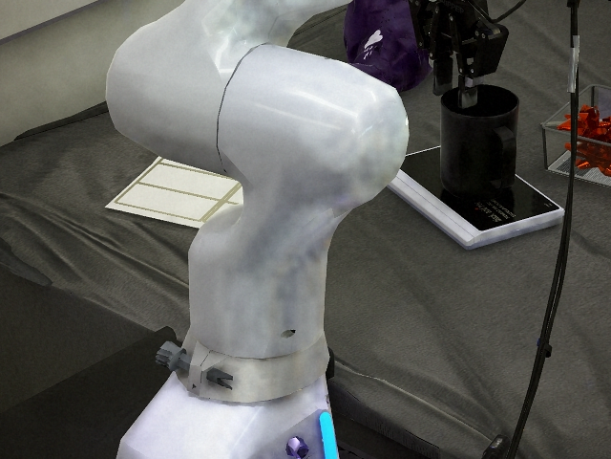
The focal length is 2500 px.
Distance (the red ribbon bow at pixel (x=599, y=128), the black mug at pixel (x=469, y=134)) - 0.18 meters.
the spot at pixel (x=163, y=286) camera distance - 2.51 meters.
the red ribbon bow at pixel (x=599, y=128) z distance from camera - 2.69 meters.
